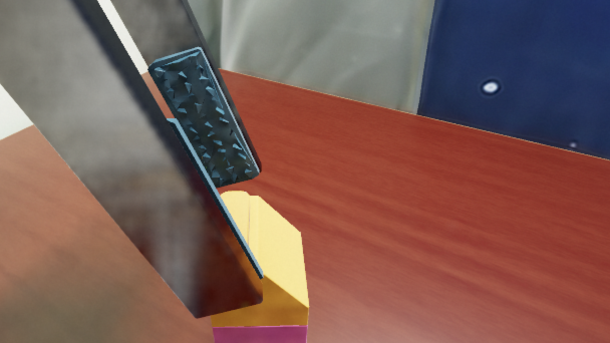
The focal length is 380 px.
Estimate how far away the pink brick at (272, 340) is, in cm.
12.8
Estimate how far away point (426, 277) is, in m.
0.261
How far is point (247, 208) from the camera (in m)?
0.124
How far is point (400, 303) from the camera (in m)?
0.245
